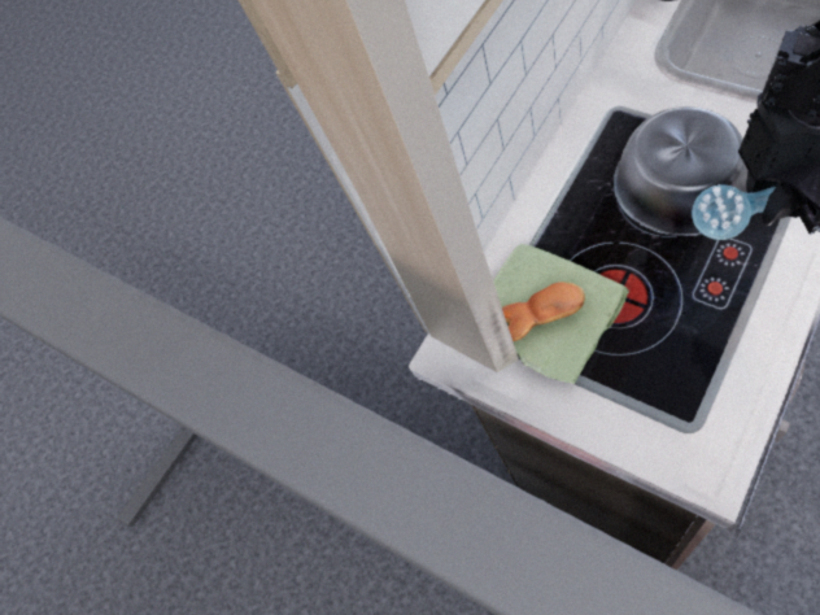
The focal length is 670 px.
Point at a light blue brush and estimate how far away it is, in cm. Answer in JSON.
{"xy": [727, 208], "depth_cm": 49.2}
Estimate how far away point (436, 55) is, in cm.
31.0
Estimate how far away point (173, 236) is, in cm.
150.8
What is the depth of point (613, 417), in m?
0.527
